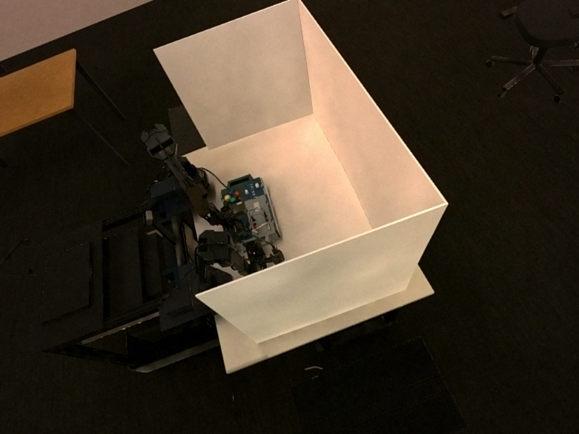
Operator: Please tell me the depth of the spot at [154, 363] as seen from the camera.
Robot: roughly 1.90 m
Operator: Estimate how far from the lens the spot at [87, 328] is.
Robot: roughly 1.35 m
Operator: Give the depth of the cart at pixel [88, 279] relative to the camera.
Robot: roughly 1.45 m
Operator: nearer the camera? the spot at [358, 321] or the spot at [341, 206]
Robot: the spot at [358, 321]
Operator: Tell me the distance from the camera to the spot at [249, 146].
Robot: roughly 1.82 m
Operator: Next, the distance between the spot at [249, 146] and the cart at pixel [88, 279].
Robot: roughly 1.00 m
